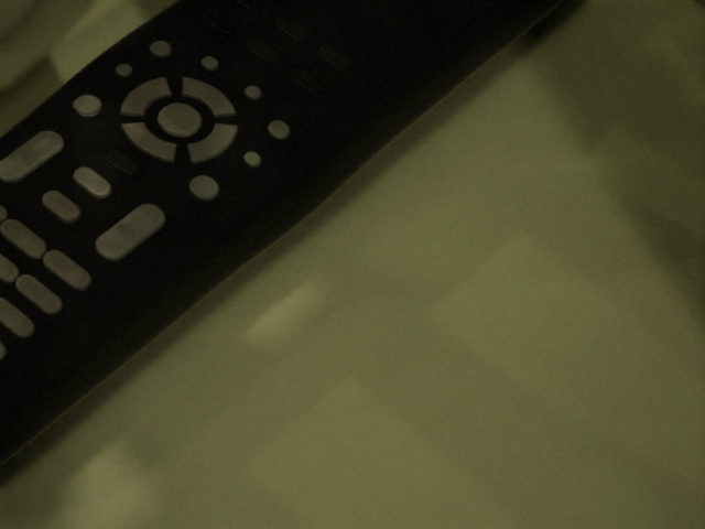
Question: distance camera point (x=7, y=216)
I need it in cm. Digits only.
Answer: 58.2

Question: How far back from the lens is point (x=176, y=229)? I need it in cm. Digits only.
Answer: 58.5

Question: Point (x=215, y=332) is how far from point (x=339, y=439)? I need it in cm. Digits only.
Answer: 3.9

